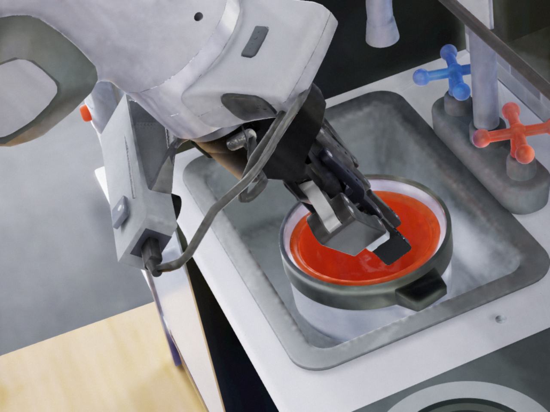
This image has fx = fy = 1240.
Give me the depth of pixel column 270, row 83. In inches, please.
26.0
depth from camera for the blue cross-shaped tap handle at pixel column 455, row 88
In inches, please.
34.9
Pixel column 252, row 20 closer than pixel column 534, row 180? Write 1 for yes and 0 for no.
1
Of the two, pixel column 223, row 43 and pixel column 521, row 245, which is closest to the camera?
pixel column 223, row 43
Guess how far the red cross-shaped knob at pixel column 486, row 136 is from the lens. In inches, please.
33.1
Tell me the distance between pixel column 534, row 180 and the red cross-shaped knob at pixel column 486, row 136. In inches, please.
1.9
Based on this photo, what's the distance between pixel column 270, row 83 and the blue cross-shaped tap handle at pixel column 455, row 88 (inches)?
10.4
